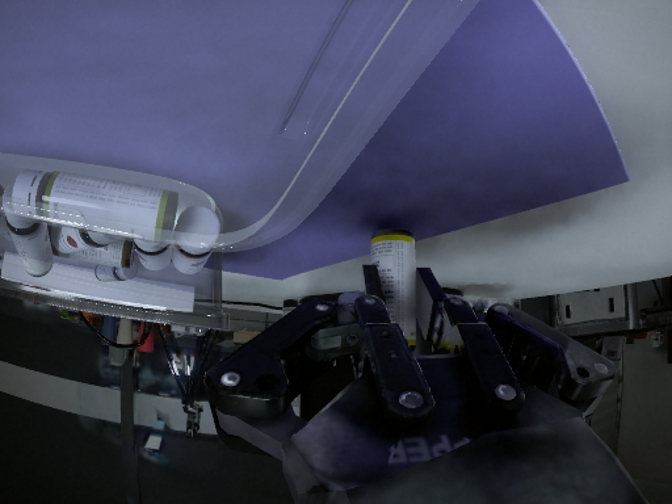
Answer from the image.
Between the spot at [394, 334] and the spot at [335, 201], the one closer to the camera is the spot at [394, 334].
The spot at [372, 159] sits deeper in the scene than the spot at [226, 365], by 0.028 m.
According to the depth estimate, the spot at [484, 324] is 0.104 m from the camera.
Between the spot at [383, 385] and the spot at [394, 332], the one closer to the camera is the spot at [383, 385].
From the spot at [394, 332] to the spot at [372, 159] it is 0.060 m.
